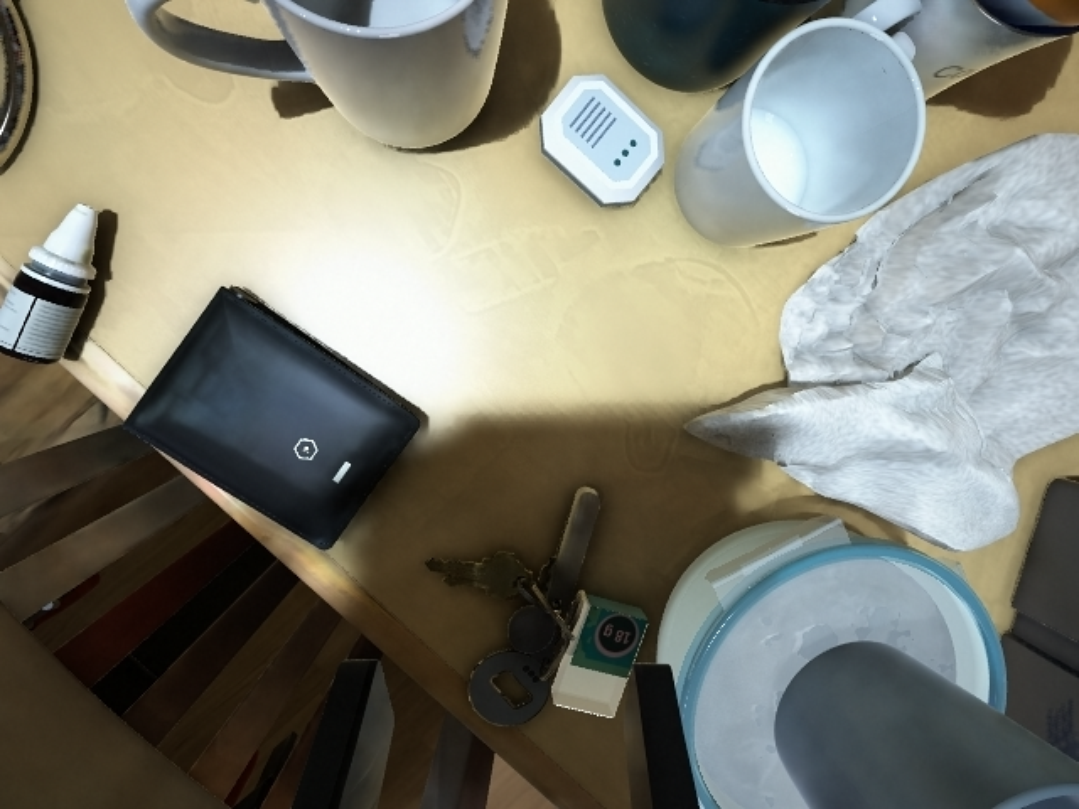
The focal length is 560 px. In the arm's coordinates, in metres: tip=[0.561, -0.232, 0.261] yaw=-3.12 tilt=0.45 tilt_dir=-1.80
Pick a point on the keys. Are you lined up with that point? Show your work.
Keys: pixel (536, 622)
Spot straight below the gripper: (484, 453)
Gap right in the image ≈ 0.028 m
Gap up in the image ≈ -0.096 m
Image right, in the arm's axes = (cos(yaw), sin(yaw)) = (cos(-3.12), sin(-3.12)) = (-1.000, -0.022)
Image up, in the arm's axes = (-sin(yaw), cos(yaw)) = (0.022, -1.000)
Move = gap right × image right + gap up × image up = 0.028 × (-1.000, -0.022) + (-0.096) × (0.022, -1.000) = (-0.030, 0.095) m
Target = tip + move = (0.561, -0.232) + (-0.030, 0.095) = (0.531, -0.137) m
Distance to move = √((-0.030)² + 0.095²) = 0.100 m
Lined up (within 0.02 m)? 0.100 ≥ 0.02, so no
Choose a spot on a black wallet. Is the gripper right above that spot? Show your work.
Black wallet: pixel (305, 447)
Spot straight below the gripper: (484, 453)
Gap right in the image ≈ -0.088 m
Gap up in the image ≈ 0.009 m
Image right, in the arm's axes = (cos(yaw), sin(yaw)) = (cos(-3.12), sin(-3.12)) = (-1.000, -0.022)
Image up, in the arm's axes = (-sin(yaw), cos(yaw)) = (0.022, -1.000)
Move = gap right × image right + gap up × image up = -0.088 × (-1.000, -0.022) + 0.009 × (0.022, -1.000) = (0.088, -0.007) m
Target = tip + move = (0.561, -0.232) + (0.088, -0.007) = (0.649, -0.239) m
Distance to move = √(0.088² + (-0.007)²) = 0.088 m
Lined up (within 0.02 m)? 0.088 ≥ 0.02, so no
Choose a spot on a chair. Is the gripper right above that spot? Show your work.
Chair: pixel (78, 747)
Spot straight below the gripper: (484, 453)
Gap right in the image ≈ -0.174 m
Gap up in the image ≈ -0.110 m
Image right, in the arm's axes = (cos(yaw), sin(yaw)) = (cos(-3.12), sin(-3.12)) = (-1.000, -0.022)
Image up, in the arm's axes = (-sin(yaw), cos(yaw)) = (0.022, -1.000)
Move = gap right × image right + gap up × image up = -0.174 × (-1.000, -0.022) + (-0.110) × (0.022, -1.000) = (0.172, 0.114) m
Target = tip + move = (0.561, -0.232) + (0.172, 0.114) = (0.733, -0.118) m
Distance to move = √(0.172² + 0.114²) = 0.206 m
Lined up (within 0.02 m)? 0.206 ≥ 0.02, so no
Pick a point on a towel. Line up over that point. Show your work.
Towel: pixel (933, 302)
Spot straight below the gripper: (484, 453)
Gap right in the image ≈ 0.227 m
Gap up in the image ≈ 0.081 m
Image right, in the arm's axes = (cos(yaw), sin(yaw)) = (cos(-3.12), sin(-3.12)) = (-1.000, -0.022)
Image up, in the arm's axes = (-sin(yaw), cos(yaw)) = (0.022, -1.000)
Move = gap right × image right + gap up × image up = 0.227 × (-1.000, -0.022) + 0.081 × (0.022, -1.000) = (-0.225, -0.086) m
Target = tip + move = (0.561, -0.232) + (-0.225, -0.086) = (0.336, -0.318) m
Distance to move = √((-0.225)² + (-0.086)²) = 0.241 m
Lined up before moving (within 0.02 m)? 0.241 ≥ 0.02, so no
